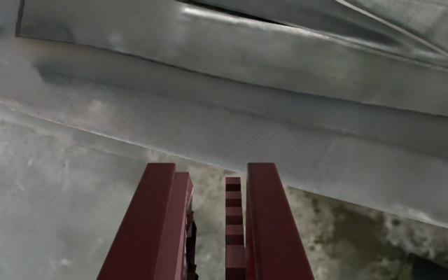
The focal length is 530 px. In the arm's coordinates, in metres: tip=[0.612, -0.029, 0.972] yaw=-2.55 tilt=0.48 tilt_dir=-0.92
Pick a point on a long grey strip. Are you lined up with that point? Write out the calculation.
Long grey strip: at (200, 38)
Spot straight below the gripper: (235, 183)
Error right in the picture: about -0.026 m
Error up in the picture: about 0.116 m
Picture right, in the arm's axes = (cos(yaw), sin(yaw)) = (cos(-2.55), sin(-2.55)) = (-0.830, -0.558)
Picture up, in the arm's axes = (-sin(yaw), cos(yaw)) = (0.558, -0.830)
Move = error right * picture right + error up * picture up = -0.026 * (-0.830, -0.558) + 0.116 * (0.558, -0.830) = (0.086, -0.082) m
Goal = tip + move = (0.612, -0.029) + (0.086, -0.082) = (0.698, -0.111) m
Length of the move = sqrt(0.086^2 + (-0.082)^2) = 0.119 m
Lined up (within 0.02 m)? 0.119 >= 0.02, so no
